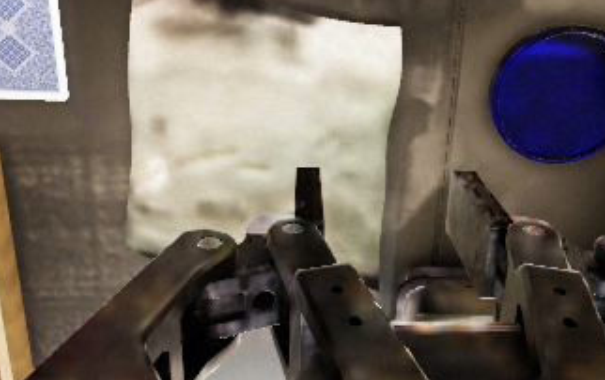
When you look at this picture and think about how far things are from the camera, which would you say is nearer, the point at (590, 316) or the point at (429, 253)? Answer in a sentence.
Of the point at (590, 316) and the point at (429, 253), the one in front from the camera's view is the point at (590, 316).
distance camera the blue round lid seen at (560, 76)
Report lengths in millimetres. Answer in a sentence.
The camera sees the blue round lid seen at (560, 76) at a depth of 316 millimeters.
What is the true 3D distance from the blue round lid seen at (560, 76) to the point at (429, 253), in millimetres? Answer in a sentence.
In the real scene, the blue round lid seen at (560, 76) and the point at (429, 253) are separated by 147 millimeters, point to point.
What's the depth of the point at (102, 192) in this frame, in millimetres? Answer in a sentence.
From where the picture was taken, the point at (102, 192) is about 371 millimeters away.
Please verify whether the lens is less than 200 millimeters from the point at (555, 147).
Nope.
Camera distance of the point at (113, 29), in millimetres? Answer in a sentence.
The point at (113, 29) lies at roughly 324 millimeters from the camera.
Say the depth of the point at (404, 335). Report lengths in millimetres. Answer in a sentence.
The distance between the lens and the point at (404, 335) is 98 millimeters.
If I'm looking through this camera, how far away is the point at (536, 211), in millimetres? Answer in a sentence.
In camera coordinates, the point at (536, 211) has a depth of 366 millimeters.
